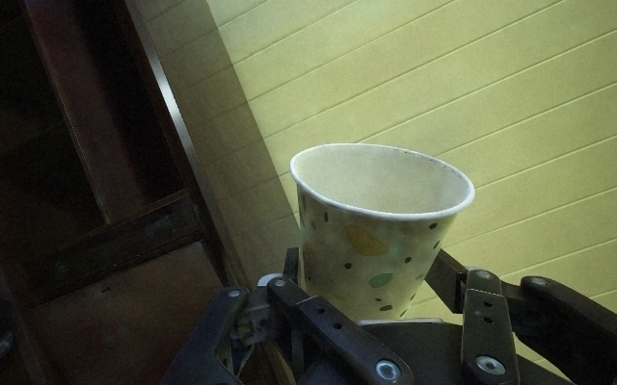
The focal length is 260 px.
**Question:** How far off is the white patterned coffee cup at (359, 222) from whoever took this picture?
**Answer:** 0.100 meters

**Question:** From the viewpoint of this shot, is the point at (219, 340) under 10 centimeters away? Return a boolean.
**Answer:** true

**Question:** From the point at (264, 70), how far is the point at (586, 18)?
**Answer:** 0.572 meters

